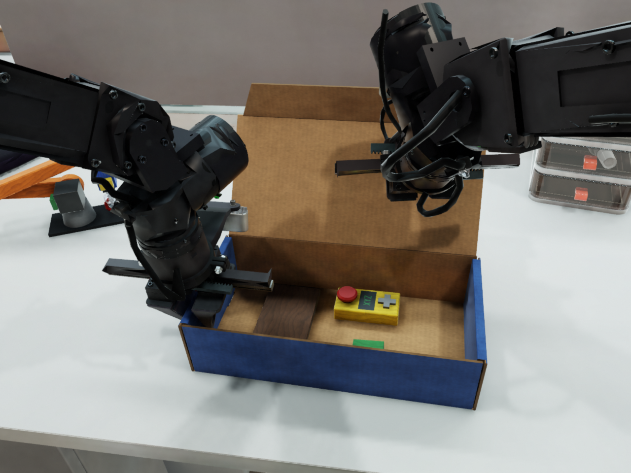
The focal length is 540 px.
The 3D distance between the spot at (545,122) and the spot at (275,456) comes to 365 millimetres.
Comparing the spot at (469,151) and the spot at (533,249), the smaller distance from the camera belongs to the spot at (469,151).
The vector from the spot at (469,151) to the spot at (533,249) has a length of 362 millimetres.
Of the spot at (329,262) and the spot at (624,121), the camera is closer to the spot at (624,121).
Measured from the camera, the closer of the spot at (545,122) and the spot at (275,456) is the spot at (545,122).
The estimated depth of the spot at (431,326) from the camera is 598 millimetres.
